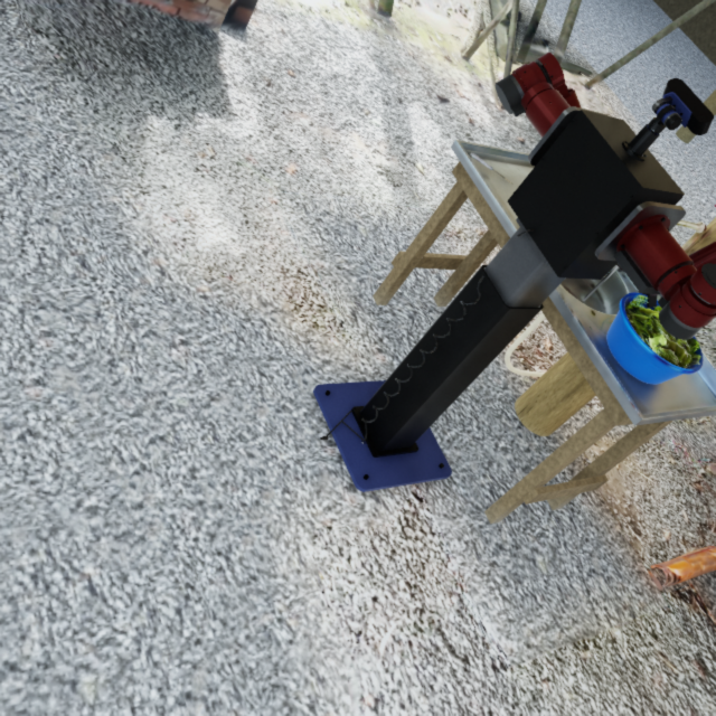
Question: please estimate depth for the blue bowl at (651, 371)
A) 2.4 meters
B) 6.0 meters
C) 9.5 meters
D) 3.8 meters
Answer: A

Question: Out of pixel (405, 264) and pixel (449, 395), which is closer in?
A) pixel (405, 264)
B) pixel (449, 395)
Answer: B

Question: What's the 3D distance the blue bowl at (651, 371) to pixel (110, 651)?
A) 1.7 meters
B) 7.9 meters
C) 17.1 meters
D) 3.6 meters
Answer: A

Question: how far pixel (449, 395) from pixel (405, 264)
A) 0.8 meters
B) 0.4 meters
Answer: A

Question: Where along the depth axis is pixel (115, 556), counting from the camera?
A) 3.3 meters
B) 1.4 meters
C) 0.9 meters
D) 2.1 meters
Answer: D

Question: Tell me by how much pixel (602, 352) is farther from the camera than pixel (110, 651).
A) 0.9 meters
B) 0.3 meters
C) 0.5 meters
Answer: C

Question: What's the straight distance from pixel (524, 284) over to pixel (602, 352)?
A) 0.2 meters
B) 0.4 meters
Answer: B

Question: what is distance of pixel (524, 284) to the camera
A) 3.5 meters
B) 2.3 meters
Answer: B

